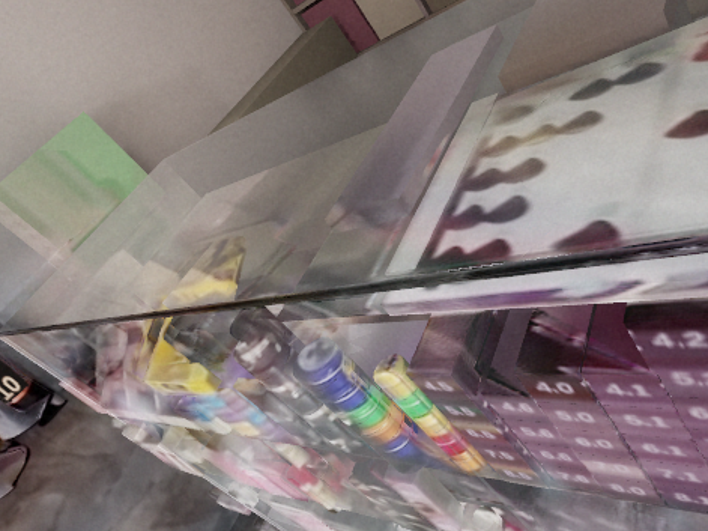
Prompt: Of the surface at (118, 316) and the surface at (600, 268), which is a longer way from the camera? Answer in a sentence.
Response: I think the surface at (118, 316).

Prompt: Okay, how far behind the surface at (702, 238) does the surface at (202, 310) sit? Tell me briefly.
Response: by 29.2 cm

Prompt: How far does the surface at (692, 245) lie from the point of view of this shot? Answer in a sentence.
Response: The camera is 23.8 cm from the surface at (692, 245).

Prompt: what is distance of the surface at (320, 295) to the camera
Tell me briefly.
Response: 41.0 cm.

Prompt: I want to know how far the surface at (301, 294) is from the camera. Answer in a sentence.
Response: It's about 42.8 cm away.

